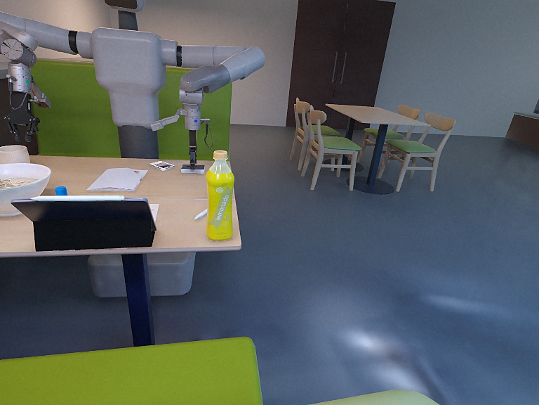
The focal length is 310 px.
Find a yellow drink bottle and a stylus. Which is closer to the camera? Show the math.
Yellow drink bottle: at (220, 219), depth ≈ 77.8 cm
Stylus: at (65, 199), depth ≈ 62.7 cm
Depths: 62.7 < 77.8
Closer: stylus
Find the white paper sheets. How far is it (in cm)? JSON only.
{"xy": [113, 177], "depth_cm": 110.2}
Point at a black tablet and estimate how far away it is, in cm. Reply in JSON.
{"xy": [65, 216], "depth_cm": 69.4}
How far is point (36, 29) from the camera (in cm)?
116.1
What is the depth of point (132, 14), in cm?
122.4
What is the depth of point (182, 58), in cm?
131.0
